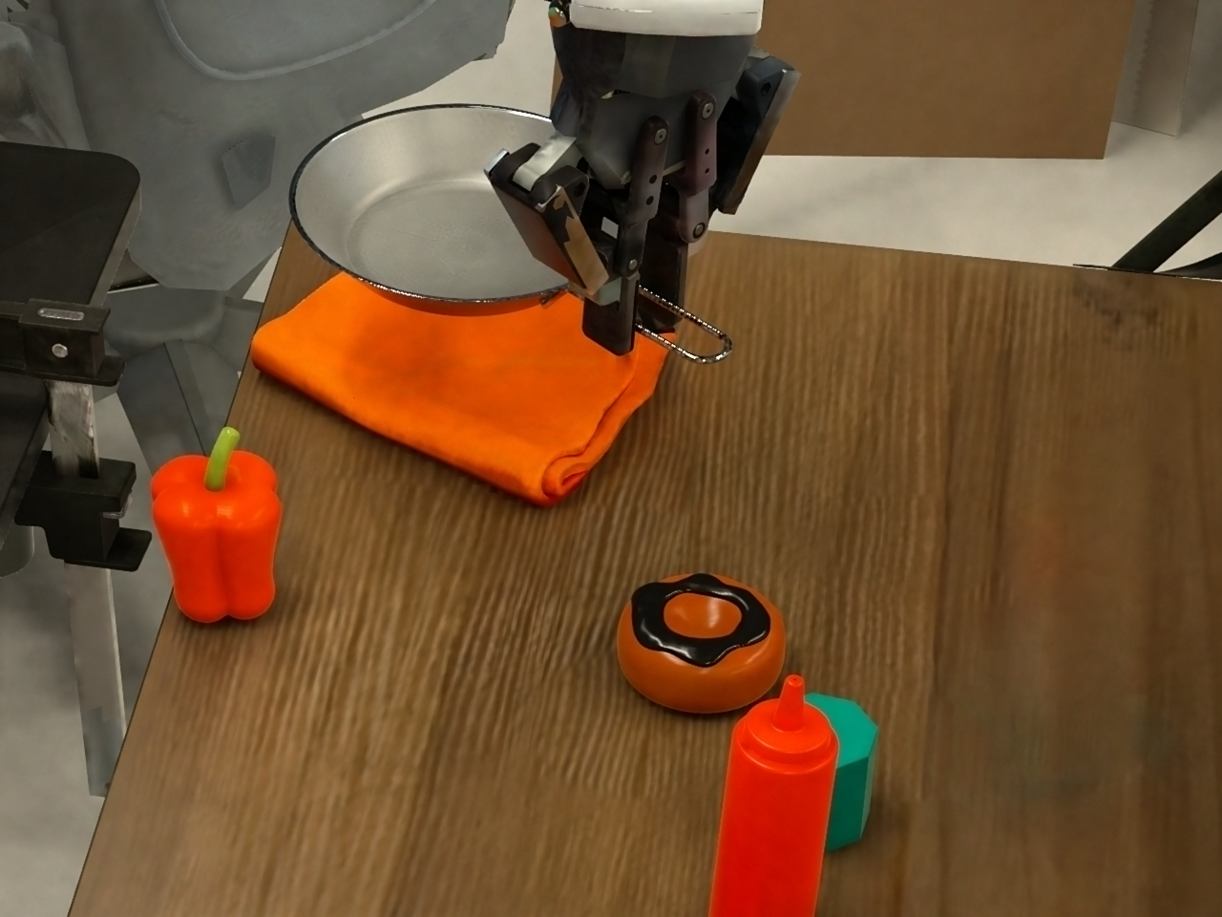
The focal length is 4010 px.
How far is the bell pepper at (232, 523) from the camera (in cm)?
146.7
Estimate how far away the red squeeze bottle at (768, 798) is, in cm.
132.4
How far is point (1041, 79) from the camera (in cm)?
297.9
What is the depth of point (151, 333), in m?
2.493
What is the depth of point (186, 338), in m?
2.498
